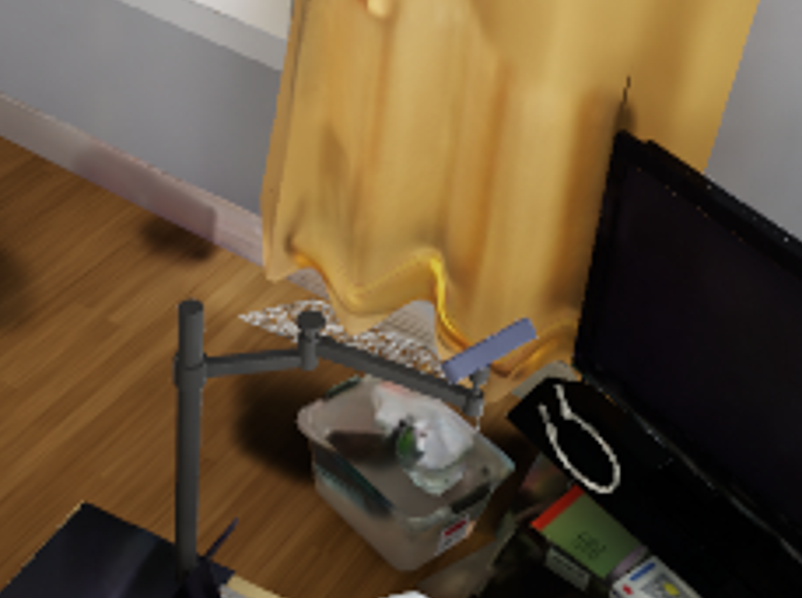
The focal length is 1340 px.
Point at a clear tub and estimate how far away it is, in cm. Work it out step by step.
Position in the image: (351, 407)
Opposite edges: (323, 395), (472, 530)
Size in the image = √((472 - 323)² + (530 - 395)²) = 201 px
Real size ≈ 49.0 cm
Distance = focal length · real size / size in the image = 1340 · 49.0 / 201 = 326.7 cm
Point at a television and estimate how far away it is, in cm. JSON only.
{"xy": [772, 368], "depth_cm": 245.7}
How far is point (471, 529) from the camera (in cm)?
329.1
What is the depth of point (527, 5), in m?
2.682
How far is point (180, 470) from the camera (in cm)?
204.1
